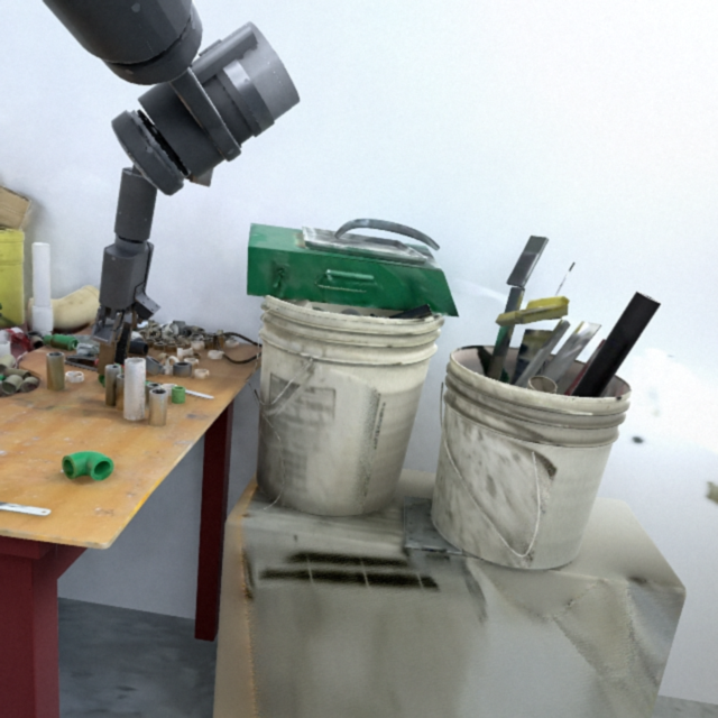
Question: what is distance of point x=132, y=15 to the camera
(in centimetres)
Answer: 34.9 cm

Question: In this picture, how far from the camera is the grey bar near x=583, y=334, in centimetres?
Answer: 103.4 cm

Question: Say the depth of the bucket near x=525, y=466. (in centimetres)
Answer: 91.7 cm

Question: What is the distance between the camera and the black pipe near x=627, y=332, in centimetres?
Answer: 86.1 cm

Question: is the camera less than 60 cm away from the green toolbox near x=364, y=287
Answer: No

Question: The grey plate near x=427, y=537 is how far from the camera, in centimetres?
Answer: 104.2 cm

